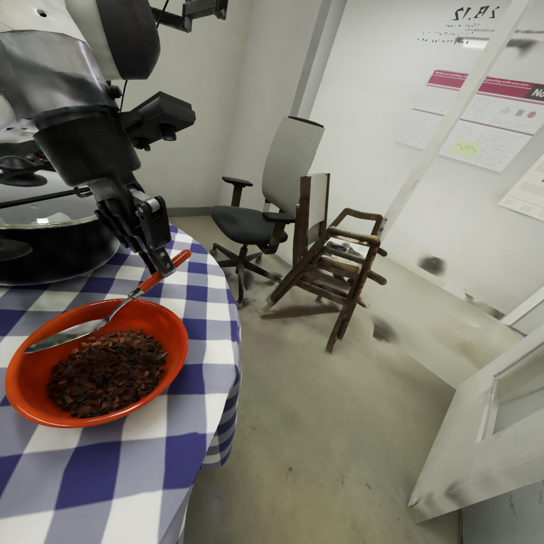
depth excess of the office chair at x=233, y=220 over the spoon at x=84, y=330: 1164 mm
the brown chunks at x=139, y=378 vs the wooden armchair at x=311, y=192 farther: the wooden armchair
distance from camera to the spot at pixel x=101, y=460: 219 mm
